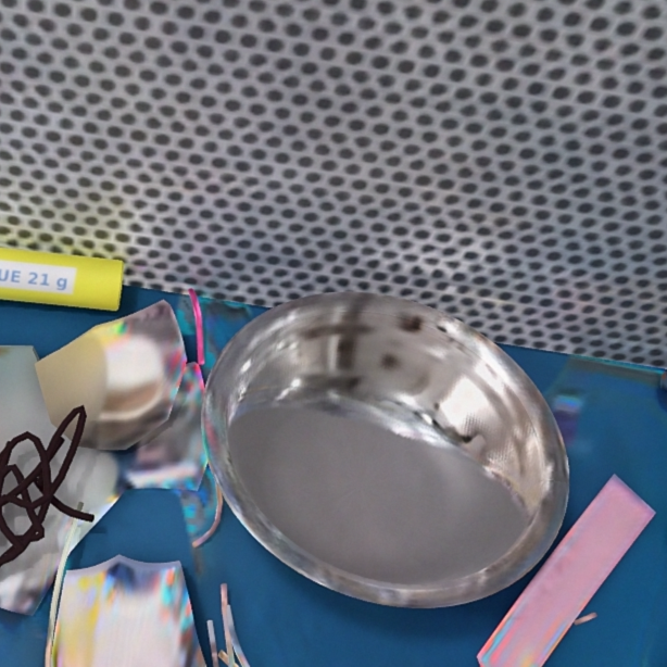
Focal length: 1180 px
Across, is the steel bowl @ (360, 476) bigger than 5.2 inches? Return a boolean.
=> true
